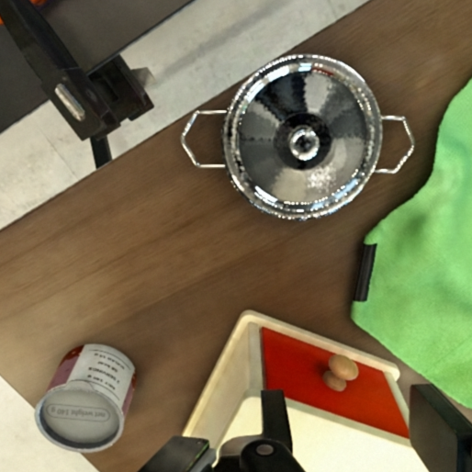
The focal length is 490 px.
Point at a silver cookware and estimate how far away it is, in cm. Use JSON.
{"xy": [283, 157], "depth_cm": 30.8}
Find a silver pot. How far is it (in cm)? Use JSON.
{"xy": [228, 171], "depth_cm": 31.2}
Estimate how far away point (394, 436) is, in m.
0.325
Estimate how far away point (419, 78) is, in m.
0.319
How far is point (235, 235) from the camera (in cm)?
36.5
